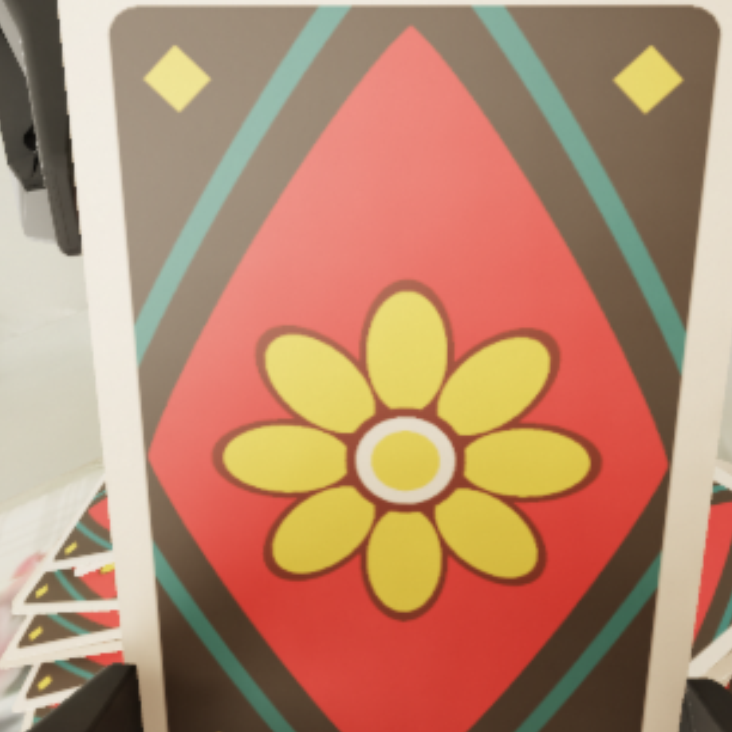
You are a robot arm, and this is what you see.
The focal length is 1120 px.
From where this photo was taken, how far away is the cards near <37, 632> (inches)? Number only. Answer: 13.6
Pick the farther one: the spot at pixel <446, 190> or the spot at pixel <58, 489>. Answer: spot at pixel <58, 489>
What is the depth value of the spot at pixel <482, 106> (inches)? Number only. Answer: 3.4
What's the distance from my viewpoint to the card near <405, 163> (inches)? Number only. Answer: 3.5
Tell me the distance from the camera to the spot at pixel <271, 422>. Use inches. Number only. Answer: 3.9
